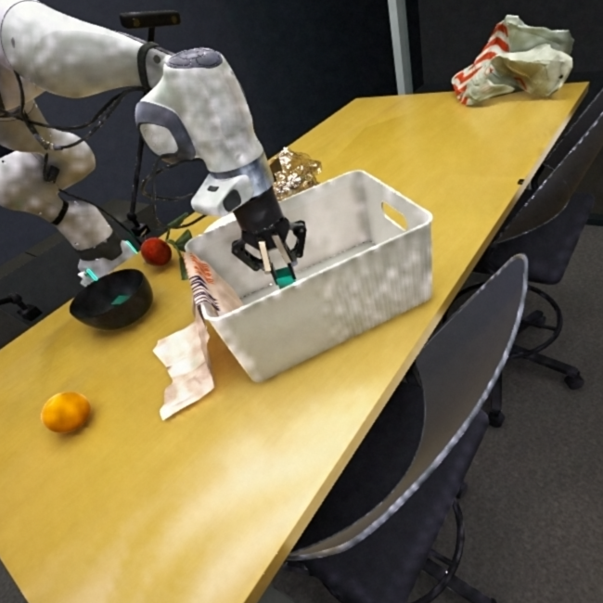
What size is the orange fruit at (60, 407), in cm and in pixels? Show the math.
True size ~ 6.8 cm
Opposite edges: (51, 397), (79, 426)
Size in pixels = sqrt((79 - 51)**2 + (426 - 397)**2) = 40 px
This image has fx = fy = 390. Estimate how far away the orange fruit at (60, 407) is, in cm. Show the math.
Distance = focal length * true size / size in pixels = 390 * 6.8 / 40 = 66.3 cm
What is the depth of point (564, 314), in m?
1.929
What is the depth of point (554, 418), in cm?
157.3
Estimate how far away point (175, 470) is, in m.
0.585
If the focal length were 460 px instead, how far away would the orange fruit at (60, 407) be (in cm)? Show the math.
Distance = focal length * true size / size in pixels = 460 * 6.8 / 40 = 78.2 cm
